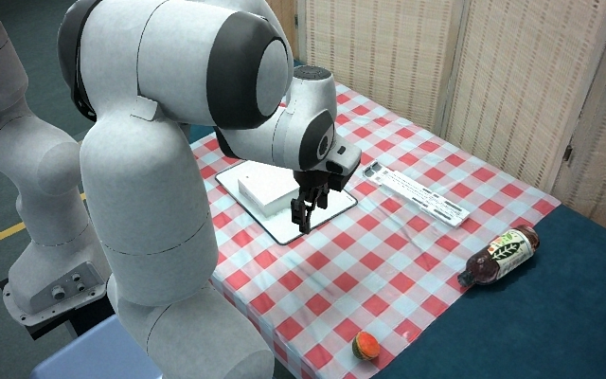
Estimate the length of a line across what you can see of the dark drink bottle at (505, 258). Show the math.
True size ≈ 6.8 cm
Edges: (493, 241), (513, 269)
Size in the image = sqrt((513 - 493)^2 + (269 - 241)^2) = 34 px
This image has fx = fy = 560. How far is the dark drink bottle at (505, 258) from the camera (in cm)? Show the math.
Distance = focal length * true size / size in the image = 560 * 6.8 / 34 = 112.0 cm
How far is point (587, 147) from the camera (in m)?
1.26
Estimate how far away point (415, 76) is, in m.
1.73
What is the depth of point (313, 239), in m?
1.24
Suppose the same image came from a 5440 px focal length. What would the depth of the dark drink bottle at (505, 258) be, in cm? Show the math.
Distance = focal length * true size / size in the image = 5440 * 6.8 / 34 = 1088.0 cm
